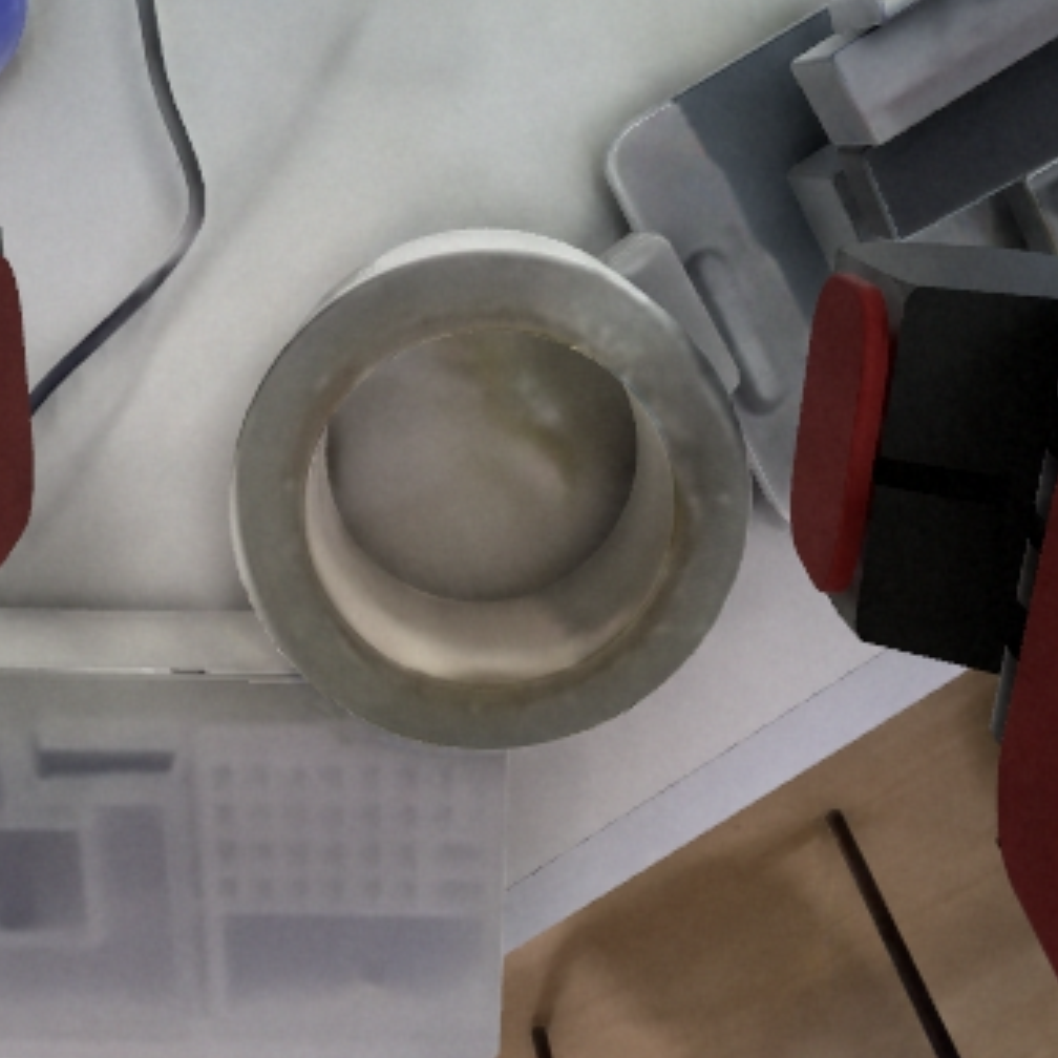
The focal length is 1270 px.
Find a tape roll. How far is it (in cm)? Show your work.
Position in the image: (700, 508)
Edge pixels: (337, 702), (644, 293)
Apparent size = sqrt((644 - 337)**2 + (702 - 293)**2) = 511 px
Actual size ~ 10.4 cm
Distance from the camera = focal length * actual size / apparent size = 1270 * 10.4 / 511 = 25.8 cm
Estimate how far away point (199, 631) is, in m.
0.306
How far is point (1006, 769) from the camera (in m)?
0.093
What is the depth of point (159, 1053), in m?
0.315
